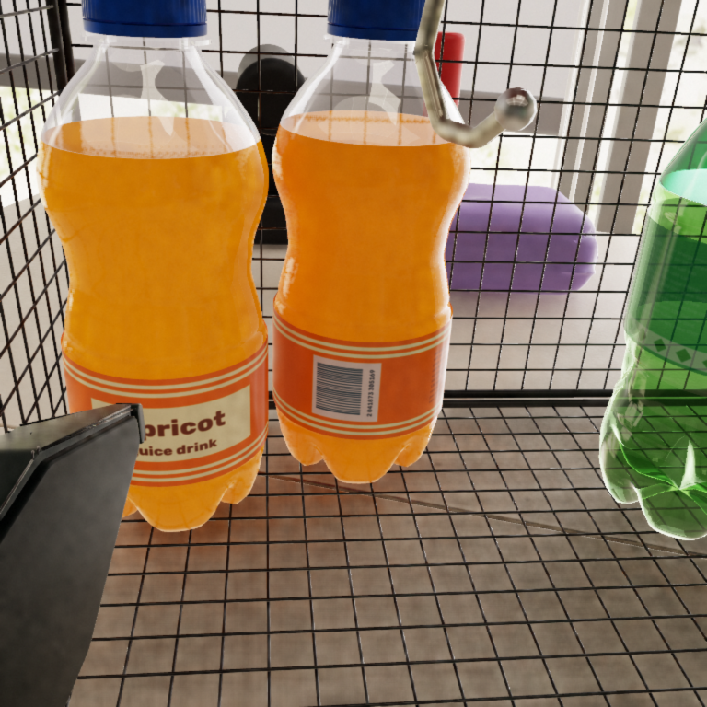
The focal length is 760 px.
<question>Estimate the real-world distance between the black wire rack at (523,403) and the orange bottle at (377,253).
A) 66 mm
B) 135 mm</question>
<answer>B</answer>
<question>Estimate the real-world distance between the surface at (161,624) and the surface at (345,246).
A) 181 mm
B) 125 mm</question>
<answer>B</answer>
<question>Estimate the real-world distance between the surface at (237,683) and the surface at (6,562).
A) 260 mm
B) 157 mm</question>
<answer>B</answer>
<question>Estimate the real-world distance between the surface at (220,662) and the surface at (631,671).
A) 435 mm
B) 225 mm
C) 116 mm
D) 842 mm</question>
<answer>C</answer>
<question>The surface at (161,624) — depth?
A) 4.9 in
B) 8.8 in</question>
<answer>B</answer>
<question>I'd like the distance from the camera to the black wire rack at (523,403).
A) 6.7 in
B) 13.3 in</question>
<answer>B</answer>
